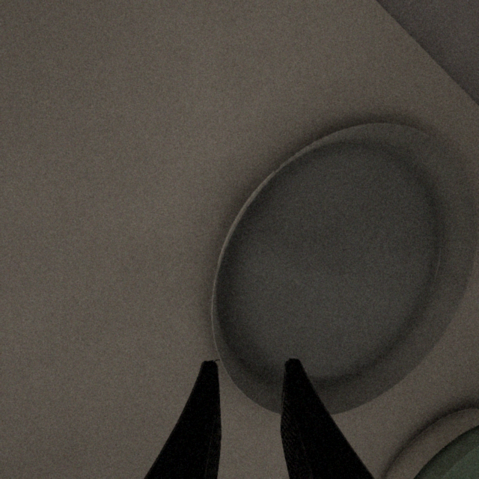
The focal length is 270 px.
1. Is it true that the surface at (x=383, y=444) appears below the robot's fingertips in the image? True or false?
true
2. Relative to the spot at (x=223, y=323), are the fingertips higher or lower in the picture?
lower
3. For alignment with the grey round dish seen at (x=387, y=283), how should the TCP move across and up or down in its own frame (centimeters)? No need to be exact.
10 centimeters right, 2 centimeters down
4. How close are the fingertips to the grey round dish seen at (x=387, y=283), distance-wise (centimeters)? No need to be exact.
about 14 centimeters
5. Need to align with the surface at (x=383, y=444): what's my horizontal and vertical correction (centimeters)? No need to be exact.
13 centimeters right, 19 centimeters down
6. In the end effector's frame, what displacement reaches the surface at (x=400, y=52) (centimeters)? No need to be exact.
8 centimeters right, 12 centimeters up, 11 centimeters forward
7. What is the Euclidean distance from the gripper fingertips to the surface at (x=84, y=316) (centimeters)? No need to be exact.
about 9 centimeters
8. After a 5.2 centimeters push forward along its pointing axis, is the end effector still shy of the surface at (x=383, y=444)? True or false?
true
